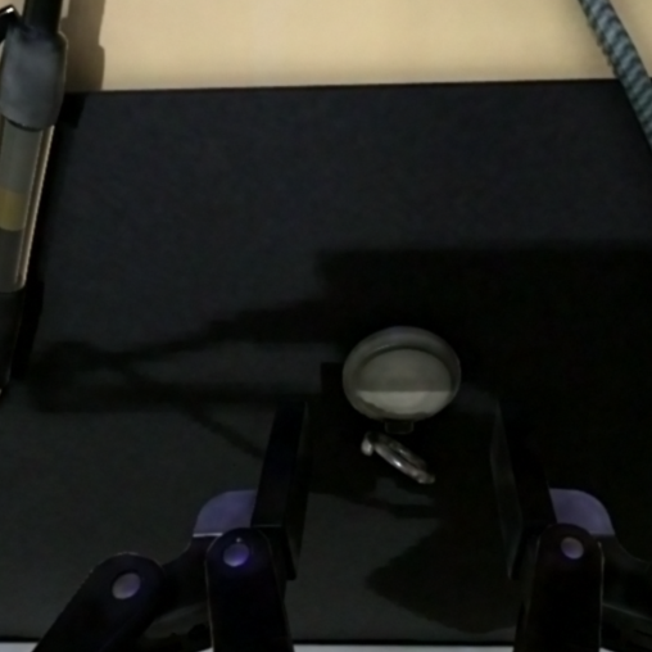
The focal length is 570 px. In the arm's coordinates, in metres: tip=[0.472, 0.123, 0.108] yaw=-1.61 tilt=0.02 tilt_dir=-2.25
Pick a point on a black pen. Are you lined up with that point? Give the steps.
Black pen: pixel (28, 102)
Spot straight below the gripper: (400, 389)
Error right in the picture ≈ -0.071 m
Error up in the picture ≈ 0.075 m
Picture right, in the arm's axes = (cos(yaw), sin(yaw)) = (cos(-1.61), sin(-1.61)) = (-0.039, -0.999)
Picture up, in the arm's axes = (-sin(yaw), cos(yaw)) = (0.999, -0.039)
Move = error right × picture right + error up × picture up = -0.071 × (-0.039, -0.999) + 0.075 × (0.999, -0.039) = (0.078, 0.068) m
Goal = tip + move = (0.472, 0.123) + (0.078, 0.068) = (0.550, 0.191) m
Distance to move = √(0.078² + 0.068²) = 0.103 m
Lined up (within 0.02 m)? 0.103 ≥ 0.02, so no
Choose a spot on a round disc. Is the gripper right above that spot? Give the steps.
Round disc: pixel (415, 376)
Spot straight below the gripper: (400, 389)
Error right in the picture ≈ 0.004 m
Error up in the picture ≈ 0.004 m
Picture right, in the arm's axes = (cos(yaw), sin(yaw)) = (cos(-1.61), sin(-1.61)) = (-0.039, -0.999)
Picture up, in the arm's axes = (-sin(yaw), cos(yaw)) = (0.999, -0.039)
Move = error right × picture right + error up × picture up = 0.004 × (-0.039, -0.999) + 0.004 × (0.999, -0.039) = (0.004, -0.004) m
Goal = tip + move = (0.472, 0.123) + (0.004, -0.004) = (0.476, 0.119) m
Distance to move = √(0.004² + (-0.004)²) = 0.006 m
Lined up (within 0.02 m)? 0.006 < 0.02, so yes
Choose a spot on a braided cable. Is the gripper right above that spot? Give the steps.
Braided cable: pixel (596, 5)
Spot straight below the gripper: (400, 389)
Error right in the picture ≈ 0.037 m
Error up in the picture ≈ 0.090 m
Picture right, in the arm's axes = (cos(yaw), sin(yaw)) = (cos(-1.61), sin(-1.61)) = (-0.039, -0.999)
Picture up, in the arm's axes = (-sin(yaw), cos(yaw)) = (0.999, -0.039)
Move = error right × picture right + error up × picture up = 0.037 × (-0.039, -0.999) + 0.090 × (0.999, -0.039) = (0.088, -0.040) m
Goal = tip + move = (0.472, 0.123) + (0.088, -0.040) = (0.560, 0.083) m
Distance to move = √(0.088² + (-0.040)²) = 0.097 m
Lined up (within 0.02 m)? 0.097 ≥ 0.02, so no
